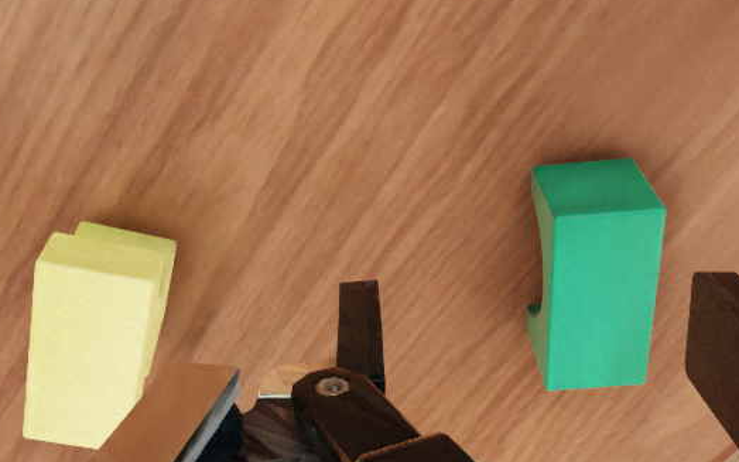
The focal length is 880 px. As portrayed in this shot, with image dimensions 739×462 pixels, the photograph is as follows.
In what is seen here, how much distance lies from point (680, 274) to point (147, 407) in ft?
0.681

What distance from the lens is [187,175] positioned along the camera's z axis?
0.821ft

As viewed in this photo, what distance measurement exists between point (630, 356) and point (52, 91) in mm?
177

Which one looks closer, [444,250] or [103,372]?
[103,372]

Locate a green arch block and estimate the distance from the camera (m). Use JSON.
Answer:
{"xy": [599, 345], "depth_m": 0.251}

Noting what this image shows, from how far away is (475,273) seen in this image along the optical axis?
273 millimetres

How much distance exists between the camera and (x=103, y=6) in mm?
223

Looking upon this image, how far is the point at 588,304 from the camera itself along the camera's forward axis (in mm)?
243

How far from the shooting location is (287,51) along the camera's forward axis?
23.2cm

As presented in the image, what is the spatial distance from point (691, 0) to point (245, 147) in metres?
0.125

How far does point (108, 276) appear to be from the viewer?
213mm

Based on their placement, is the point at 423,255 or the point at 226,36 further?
the point at 423,255

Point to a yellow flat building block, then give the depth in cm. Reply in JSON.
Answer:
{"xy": [91, 283], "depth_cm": 21.4}

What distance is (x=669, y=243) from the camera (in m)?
0.270

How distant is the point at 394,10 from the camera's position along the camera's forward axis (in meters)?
0.228

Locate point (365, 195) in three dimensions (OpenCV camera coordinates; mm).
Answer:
(-1, -10, 256)

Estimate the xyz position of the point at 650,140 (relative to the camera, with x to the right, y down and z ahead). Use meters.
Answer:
(0.079, -0.026, 0.251)

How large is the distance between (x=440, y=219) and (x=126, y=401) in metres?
0.103
